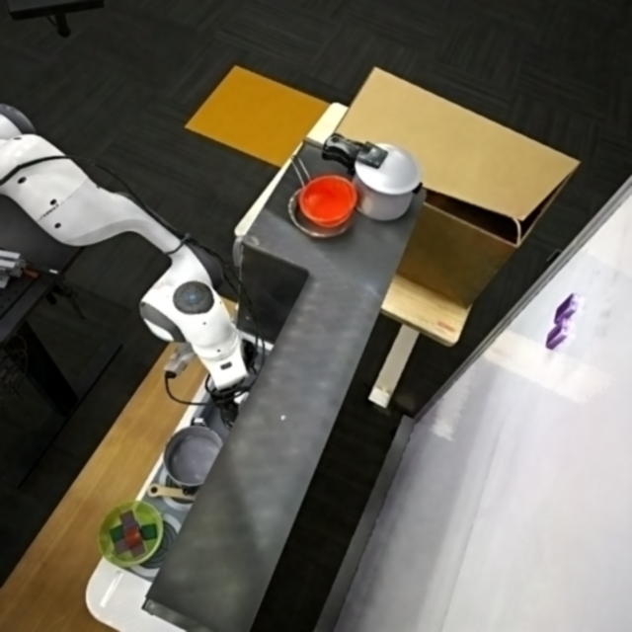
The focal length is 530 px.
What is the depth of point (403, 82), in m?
1.641
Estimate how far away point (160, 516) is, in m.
1.039
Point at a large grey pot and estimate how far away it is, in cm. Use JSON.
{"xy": [374, 201], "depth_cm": 102.4}
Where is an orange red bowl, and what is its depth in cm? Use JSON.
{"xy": [324, 195], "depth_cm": 105.6}
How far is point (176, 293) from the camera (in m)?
0.912
